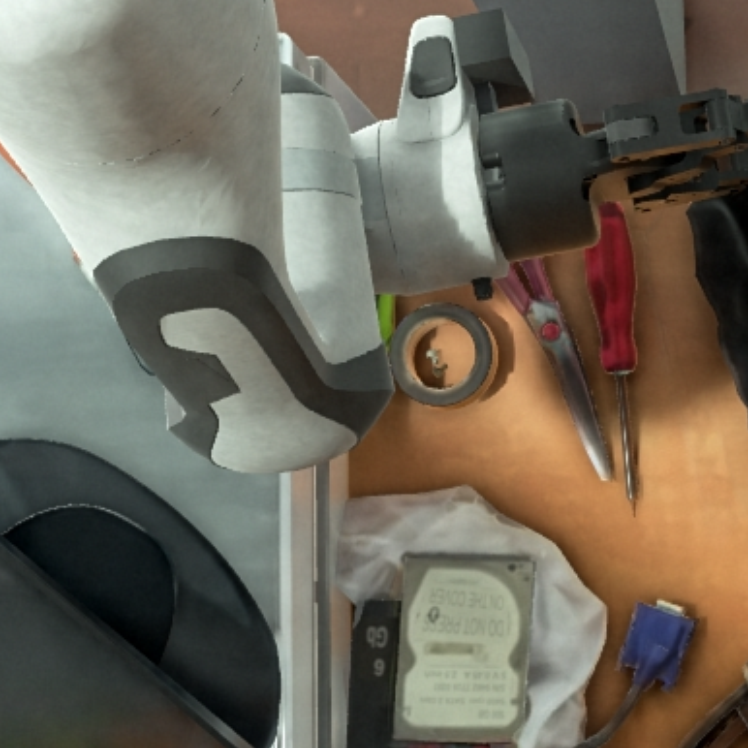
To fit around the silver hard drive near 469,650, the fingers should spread 0.071 m.
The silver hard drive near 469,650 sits 1.139 m from the camera.
